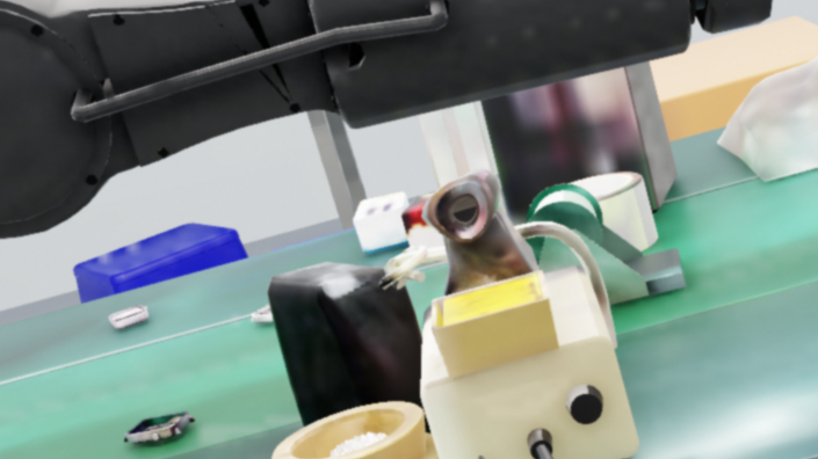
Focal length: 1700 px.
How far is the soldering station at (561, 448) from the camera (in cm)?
99.0
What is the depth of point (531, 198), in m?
1.592
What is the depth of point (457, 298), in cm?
101.6
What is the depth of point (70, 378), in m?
1.560
